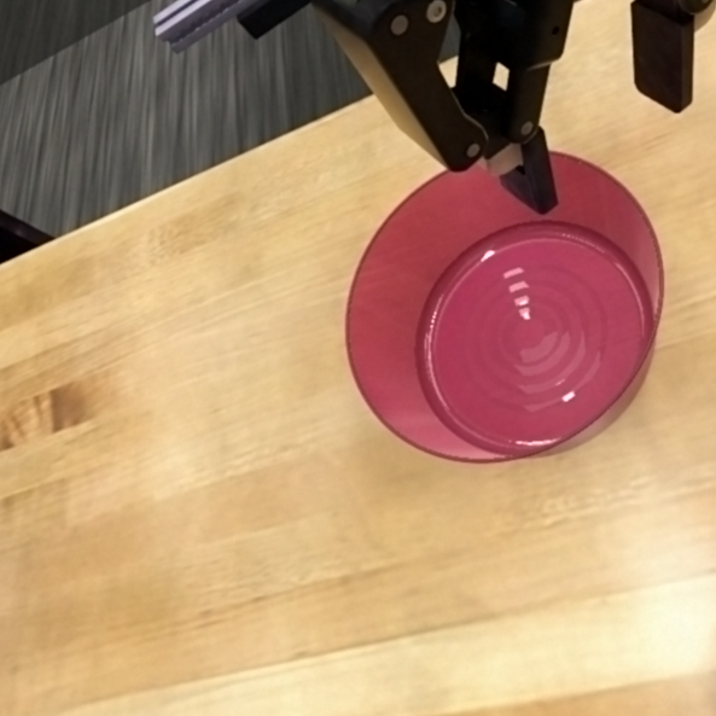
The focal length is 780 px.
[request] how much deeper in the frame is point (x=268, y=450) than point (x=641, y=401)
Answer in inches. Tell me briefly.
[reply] Something like 3.1 in.
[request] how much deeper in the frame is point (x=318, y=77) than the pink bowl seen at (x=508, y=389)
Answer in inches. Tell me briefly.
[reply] Something like 64.7 in.
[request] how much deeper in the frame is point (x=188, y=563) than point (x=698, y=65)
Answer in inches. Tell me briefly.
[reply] Something like 2.0 in.
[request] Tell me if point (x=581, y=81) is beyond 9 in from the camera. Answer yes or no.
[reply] Yes.
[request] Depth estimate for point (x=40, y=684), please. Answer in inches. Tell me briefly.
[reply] Estimated at 15.1 in.
